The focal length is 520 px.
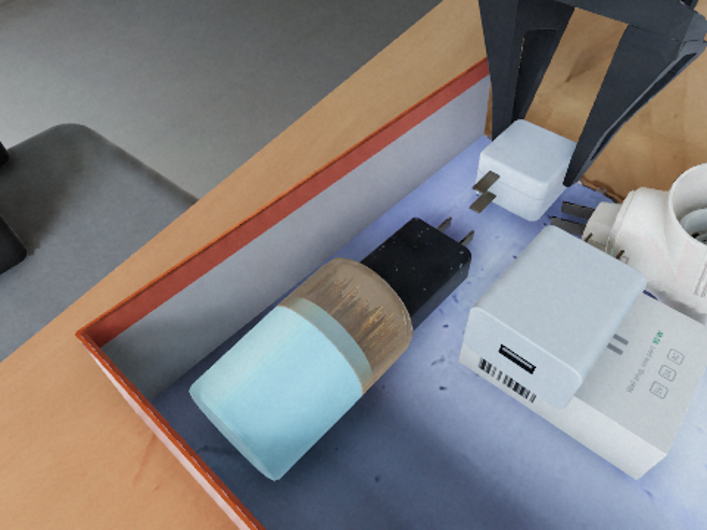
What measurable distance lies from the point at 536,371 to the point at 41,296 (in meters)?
0.450

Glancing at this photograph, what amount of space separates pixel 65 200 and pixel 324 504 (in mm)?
489

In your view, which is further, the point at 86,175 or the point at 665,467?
the point at 86,175

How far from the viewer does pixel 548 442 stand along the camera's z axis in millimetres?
180

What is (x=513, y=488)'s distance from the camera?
0.562 ft

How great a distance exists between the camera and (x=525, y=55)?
0.833ft

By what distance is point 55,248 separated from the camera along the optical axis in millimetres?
506

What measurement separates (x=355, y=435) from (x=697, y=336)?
12.6 cm

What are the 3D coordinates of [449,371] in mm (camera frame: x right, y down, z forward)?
(38, 41, 200)

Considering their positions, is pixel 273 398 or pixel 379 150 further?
pixel 379 150

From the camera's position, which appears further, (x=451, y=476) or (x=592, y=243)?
(x=592, y=243)

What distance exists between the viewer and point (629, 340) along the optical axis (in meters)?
0.177

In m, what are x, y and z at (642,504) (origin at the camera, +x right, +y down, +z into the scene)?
(0.096, 0.079, 0.166)

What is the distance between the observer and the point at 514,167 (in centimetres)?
23.2

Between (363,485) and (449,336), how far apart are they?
0.221 feet

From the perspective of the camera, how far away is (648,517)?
16.3cm

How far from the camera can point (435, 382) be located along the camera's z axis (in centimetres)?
19.7
